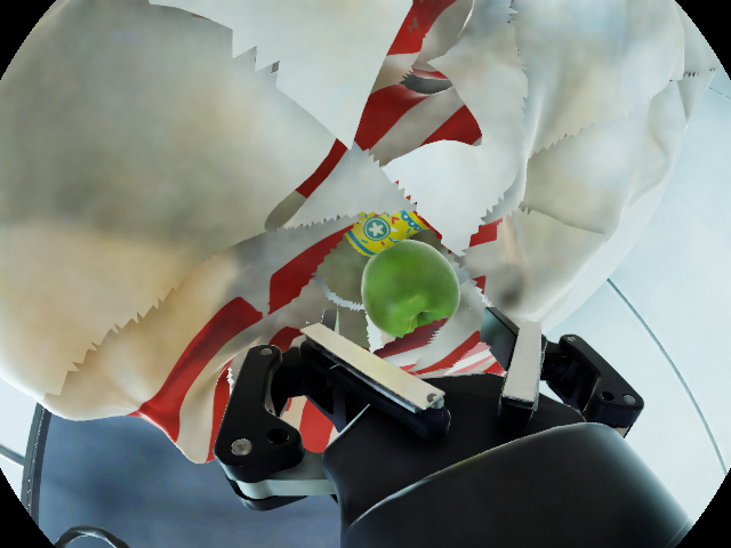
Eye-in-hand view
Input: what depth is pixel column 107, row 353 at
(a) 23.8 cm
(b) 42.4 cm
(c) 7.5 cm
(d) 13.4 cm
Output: (c)
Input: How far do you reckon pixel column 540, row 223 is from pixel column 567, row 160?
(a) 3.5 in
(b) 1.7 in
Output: (b)
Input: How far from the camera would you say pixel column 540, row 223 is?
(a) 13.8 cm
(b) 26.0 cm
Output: (a)
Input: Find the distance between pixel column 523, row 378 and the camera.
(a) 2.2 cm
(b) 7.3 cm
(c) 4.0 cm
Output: (b)
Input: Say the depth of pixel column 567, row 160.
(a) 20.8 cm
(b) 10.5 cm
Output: (b)
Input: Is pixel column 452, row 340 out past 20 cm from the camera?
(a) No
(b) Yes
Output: (b)
